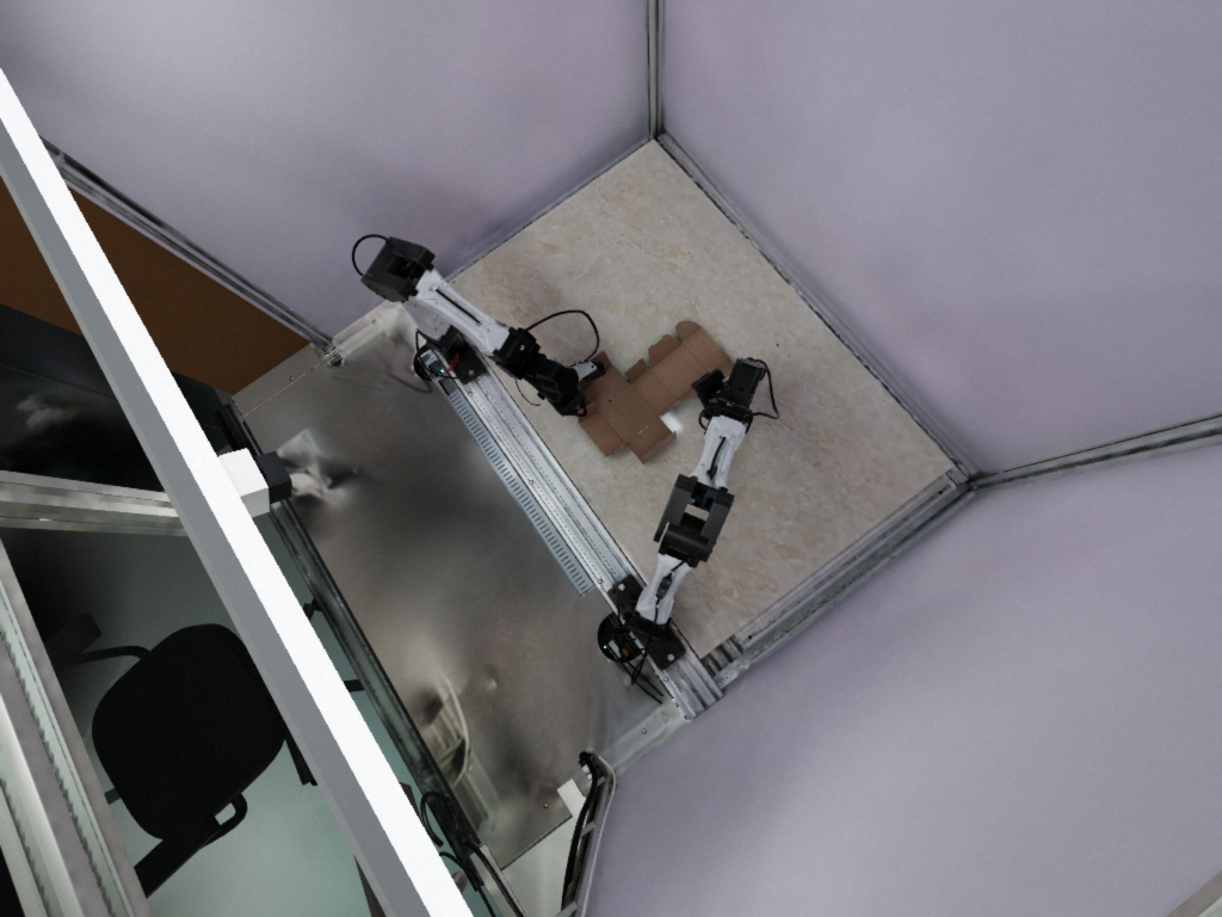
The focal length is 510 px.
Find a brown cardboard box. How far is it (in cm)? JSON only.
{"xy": [619, 429], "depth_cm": 120.3}
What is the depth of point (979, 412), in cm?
103.1
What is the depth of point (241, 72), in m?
0.766
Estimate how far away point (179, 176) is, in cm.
82.6
